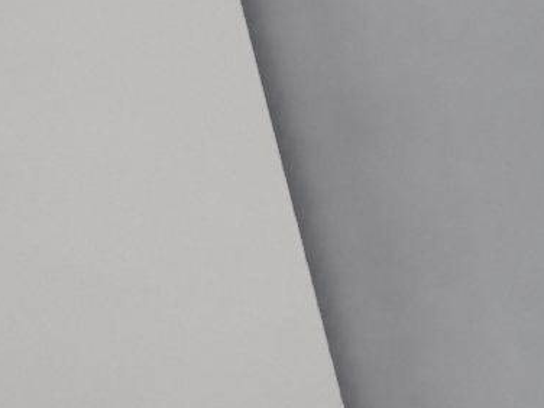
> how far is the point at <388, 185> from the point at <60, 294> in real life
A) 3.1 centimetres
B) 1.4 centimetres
A
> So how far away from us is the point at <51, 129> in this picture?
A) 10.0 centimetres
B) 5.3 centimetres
A
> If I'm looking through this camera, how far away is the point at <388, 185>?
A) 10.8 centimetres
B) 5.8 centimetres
A
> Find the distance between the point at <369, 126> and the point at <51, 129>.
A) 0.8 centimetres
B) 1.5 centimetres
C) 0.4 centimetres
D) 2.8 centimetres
D
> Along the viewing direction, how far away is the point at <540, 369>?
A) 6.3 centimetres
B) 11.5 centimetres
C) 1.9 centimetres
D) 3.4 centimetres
B
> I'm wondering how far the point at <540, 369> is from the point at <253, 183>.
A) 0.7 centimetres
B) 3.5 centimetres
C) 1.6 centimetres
B
